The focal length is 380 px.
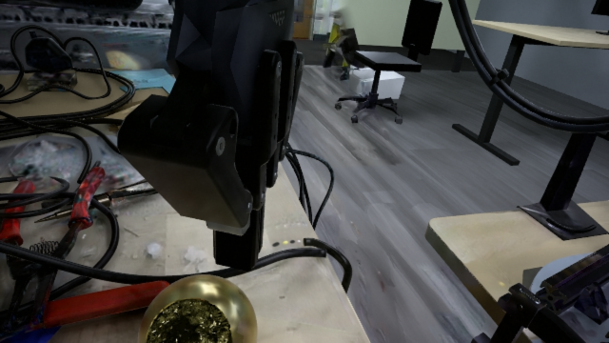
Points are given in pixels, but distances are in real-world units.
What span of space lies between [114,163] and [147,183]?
3.08 inches

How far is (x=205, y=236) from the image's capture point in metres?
0.359

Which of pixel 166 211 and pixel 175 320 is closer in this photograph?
pixel 175 320

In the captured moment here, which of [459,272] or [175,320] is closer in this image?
[175,320]

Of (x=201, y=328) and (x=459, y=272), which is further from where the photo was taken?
(x=459, y=272)

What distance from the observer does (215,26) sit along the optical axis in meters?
0.109

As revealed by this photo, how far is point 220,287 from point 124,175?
10.67 inches

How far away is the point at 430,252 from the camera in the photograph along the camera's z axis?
1759mm

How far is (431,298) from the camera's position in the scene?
1.508m

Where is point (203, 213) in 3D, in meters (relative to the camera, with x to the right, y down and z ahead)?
(-0.037, 0.015, 0.141)

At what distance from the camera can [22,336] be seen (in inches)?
9.80

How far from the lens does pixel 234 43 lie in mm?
112

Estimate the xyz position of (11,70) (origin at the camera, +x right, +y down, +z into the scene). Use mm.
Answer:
(-545, -189, 716)

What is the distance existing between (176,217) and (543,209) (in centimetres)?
51.6

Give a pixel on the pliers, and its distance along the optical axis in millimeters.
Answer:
[24, 273], 272 millimeters

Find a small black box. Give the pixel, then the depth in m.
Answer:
(38,55), 0.587 m

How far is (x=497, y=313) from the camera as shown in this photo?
398 mm

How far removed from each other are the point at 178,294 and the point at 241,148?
0.101 metres

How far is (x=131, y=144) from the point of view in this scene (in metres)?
0.103
